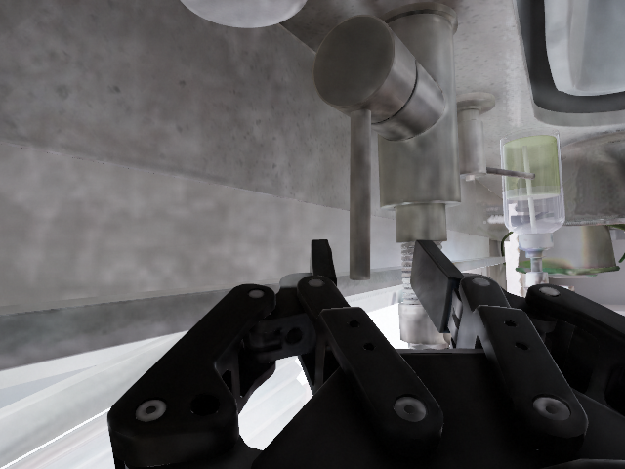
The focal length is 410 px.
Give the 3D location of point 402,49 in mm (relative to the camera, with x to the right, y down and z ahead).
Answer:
(41, -83, 184)

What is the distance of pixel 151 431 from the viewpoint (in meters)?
0.071

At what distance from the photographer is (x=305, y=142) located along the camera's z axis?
27.5cm

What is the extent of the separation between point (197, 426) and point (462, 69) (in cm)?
33.6

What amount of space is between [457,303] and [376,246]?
0.805ft

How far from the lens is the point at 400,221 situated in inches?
9.80

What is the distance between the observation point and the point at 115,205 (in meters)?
0.154

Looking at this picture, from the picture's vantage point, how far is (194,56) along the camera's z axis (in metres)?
0.192

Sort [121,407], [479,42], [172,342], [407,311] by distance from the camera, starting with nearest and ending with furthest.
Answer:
[121,407]
[172,342]
[407,311]
[479,42]

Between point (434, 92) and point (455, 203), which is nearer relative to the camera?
point (434, 92)

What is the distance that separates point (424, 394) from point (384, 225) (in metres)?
0.325

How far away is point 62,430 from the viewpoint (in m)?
0.157

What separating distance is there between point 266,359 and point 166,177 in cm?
9.7

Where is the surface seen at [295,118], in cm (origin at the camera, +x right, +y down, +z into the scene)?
(-1.1, -7.6, 26.6)

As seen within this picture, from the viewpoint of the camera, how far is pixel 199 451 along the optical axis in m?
0.073

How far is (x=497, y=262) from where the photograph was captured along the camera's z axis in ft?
2.765

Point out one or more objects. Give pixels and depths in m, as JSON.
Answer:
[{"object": "clear soap dispenser", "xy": [540, 196], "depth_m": 0.482}, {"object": "faucet", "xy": [428, 145], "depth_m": 0.234}, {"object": "tap lever", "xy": [363, 86], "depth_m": 0.182}, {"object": "soap dispenser cap", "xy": [545, 242], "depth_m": 0.492}]

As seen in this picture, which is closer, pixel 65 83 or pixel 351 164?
pixel 65 83
